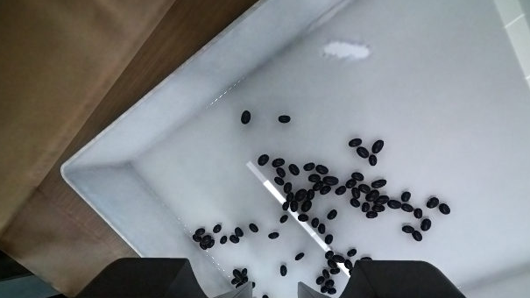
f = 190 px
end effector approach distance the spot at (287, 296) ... 2.2 cm
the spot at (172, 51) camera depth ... 12.0 cm
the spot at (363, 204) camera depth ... 13.8 cm
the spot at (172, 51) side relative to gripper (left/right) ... left
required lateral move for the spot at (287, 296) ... right
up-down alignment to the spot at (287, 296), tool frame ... 4.0 cm down
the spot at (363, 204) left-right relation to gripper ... right
